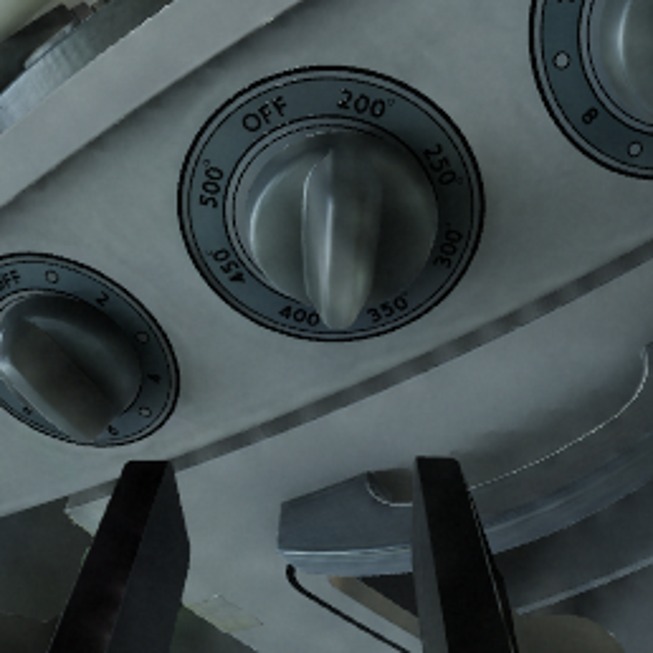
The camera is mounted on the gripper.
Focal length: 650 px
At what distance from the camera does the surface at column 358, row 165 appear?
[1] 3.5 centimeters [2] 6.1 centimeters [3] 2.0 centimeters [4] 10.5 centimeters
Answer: [4]
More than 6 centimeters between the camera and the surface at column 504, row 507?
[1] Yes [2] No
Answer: [1]
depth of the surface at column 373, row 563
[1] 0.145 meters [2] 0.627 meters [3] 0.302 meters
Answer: [1]
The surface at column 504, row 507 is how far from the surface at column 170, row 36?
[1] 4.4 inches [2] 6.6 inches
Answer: [1]
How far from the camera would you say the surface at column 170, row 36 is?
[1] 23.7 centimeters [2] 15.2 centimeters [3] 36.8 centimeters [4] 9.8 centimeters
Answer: [4]
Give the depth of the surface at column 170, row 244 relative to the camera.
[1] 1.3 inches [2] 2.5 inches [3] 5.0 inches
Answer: [3]
